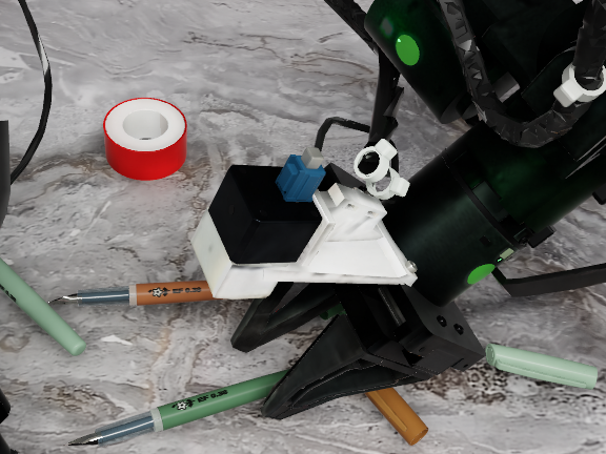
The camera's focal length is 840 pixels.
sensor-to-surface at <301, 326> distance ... 458 mm.
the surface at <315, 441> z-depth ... 414 mm.
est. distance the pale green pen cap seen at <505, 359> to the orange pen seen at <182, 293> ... 176 mm.
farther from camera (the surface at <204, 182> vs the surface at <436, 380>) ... The surface at <204, 182>.
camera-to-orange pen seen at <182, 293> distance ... 452 mm.
